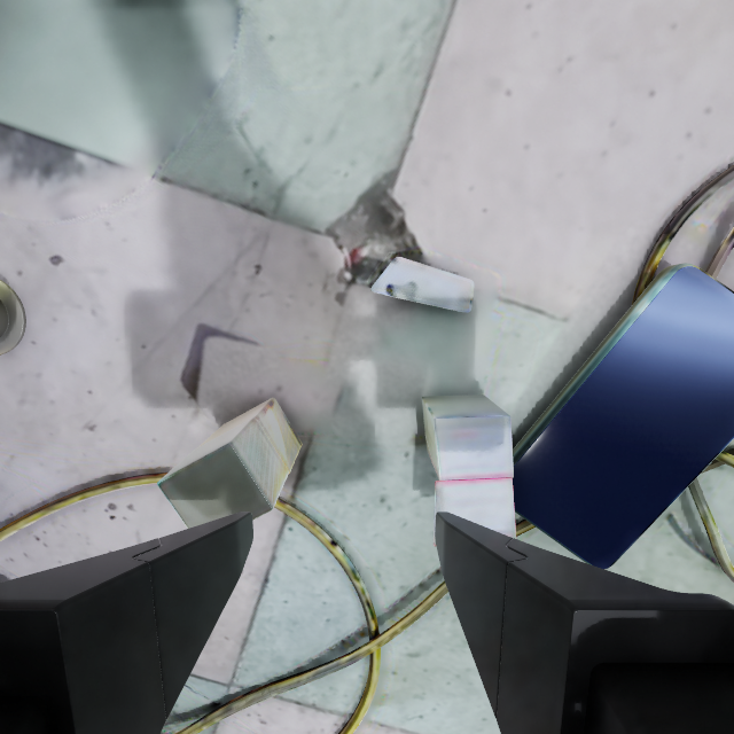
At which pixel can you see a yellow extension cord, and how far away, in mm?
(242,703), 258 mm

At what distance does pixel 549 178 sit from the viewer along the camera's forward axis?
0.210 metres

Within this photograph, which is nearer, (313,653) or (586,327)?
(586,327)

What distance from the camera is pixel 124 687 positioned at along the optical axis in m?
0.071

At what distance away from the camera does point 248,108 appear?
0.666 feet

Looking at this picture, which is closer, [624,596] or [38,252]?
[624,596]

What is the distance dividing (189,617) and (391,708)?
0.844ft

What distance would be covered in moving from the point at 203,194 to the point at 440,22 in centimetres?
15.1

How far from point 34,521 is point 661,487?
0.362m

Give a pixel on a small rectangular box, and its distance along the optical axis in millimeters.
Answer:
[239,476], 159 millimeters

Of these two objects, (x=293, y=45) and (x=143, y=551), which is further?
(x=293, y=45)

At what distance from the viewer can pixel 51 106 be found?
0.203 meters

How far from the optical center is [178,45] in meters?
0.198

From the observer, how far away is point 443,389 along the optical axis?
0.230 m

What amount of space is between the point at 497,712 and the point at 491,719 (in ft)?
0.857

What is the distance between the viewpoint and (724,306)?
0.198 meters

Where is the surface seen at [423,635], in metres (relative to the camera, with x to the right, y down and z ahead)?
(0.038, 0.179, 0.259)

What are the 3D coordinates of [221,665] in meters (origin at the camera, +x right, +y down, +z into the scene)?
(-0.098, 0.201, 0.262)

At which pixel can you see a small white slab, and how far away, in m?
(447,295), 0.203 m

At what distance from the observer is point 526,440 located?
0.731 feet
